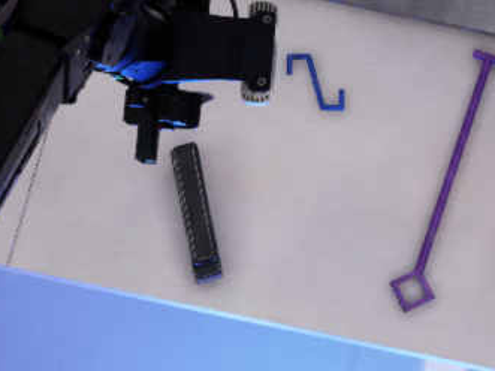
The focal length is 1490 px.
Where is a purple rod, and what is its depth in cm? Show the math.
Pixel: (477, 94)
Edge pixels: (406, 312), (484, 52)
Apparent size = √((484 - 406)² + (312 - 52)²) = 271 px
Actual size ≈ 24.7 cm
Distance from the camera = focal length × actual size / apparent size = 1490 × 24.7 / 271 = 135.8 cm
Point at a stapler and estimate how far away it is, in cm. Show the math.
Pixel: (192, 186)
Edge pixels: (182, 145), (209, 281)
Apparent size = √((209 - 182)² + (281 - 145)²) = 139 px
Actual size ≈ 11.6 cm
Distance from the camera = focal length × actual size / apparent size = 1490 × 11.6 / 139 = 124.3 cm
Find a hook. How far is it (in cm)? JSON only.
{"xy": [335, 106], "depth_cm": 131.3}
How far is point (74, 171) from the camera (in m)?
1.28
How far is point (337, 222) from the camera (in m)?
1.29
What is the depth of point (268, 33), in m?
1.06
